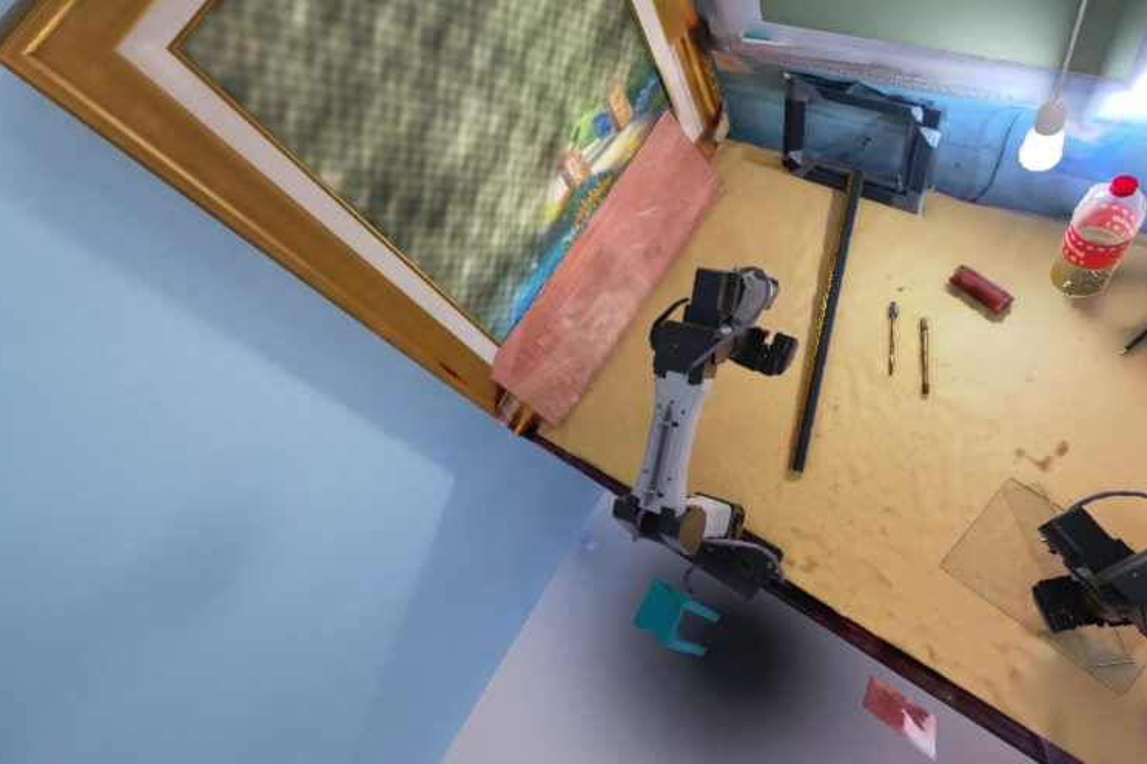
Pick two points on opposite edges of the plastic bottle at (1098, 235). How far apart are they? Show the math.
Actual size ≈ 9.1 cm
Endpoints: (1071, 220), (1125, 251)
Size in pixels = √((1125 - 1071)² + (251 - 220)²) = 62 px
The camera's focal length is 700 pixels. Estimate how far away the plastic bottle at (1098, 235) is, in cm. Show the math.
Distance = focal length × actual size / size in pixels = 700 × 9.1 / 62 = 102.7 cm
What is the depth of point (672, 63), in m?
1.42
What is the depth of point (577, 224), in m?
1.43
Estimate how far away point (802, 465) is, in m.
1.27
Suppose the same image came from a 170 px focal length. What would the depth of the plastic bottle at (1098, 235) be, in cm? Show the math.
Distance = focal length × actual size / size in pixels = 170 × 9.1 / 62 = 25.0 cm
